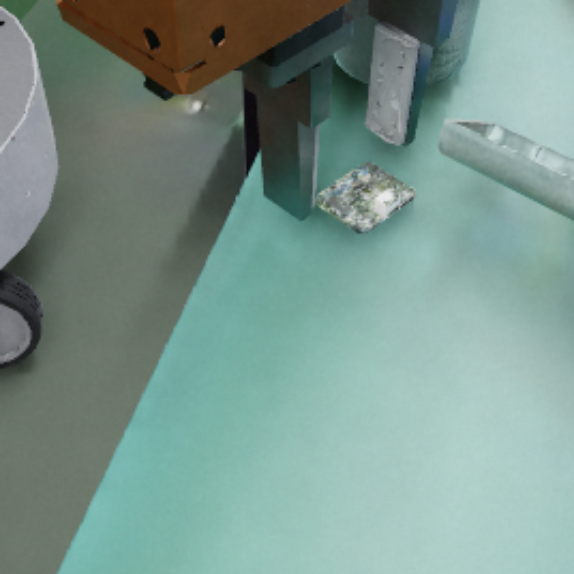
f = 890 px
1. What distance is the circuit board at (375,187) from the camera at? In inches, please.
around 11.4 in
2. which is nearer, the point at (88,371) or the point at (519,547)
the point at (519,547)
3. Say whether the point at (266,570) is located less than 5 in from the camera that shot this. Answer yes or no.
no
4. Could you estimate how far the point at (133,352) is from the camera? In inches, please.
around 46.3 in
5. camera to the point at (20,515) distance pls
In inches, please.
around 40.2 in
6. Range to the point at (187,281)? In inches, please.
around 49.6 in
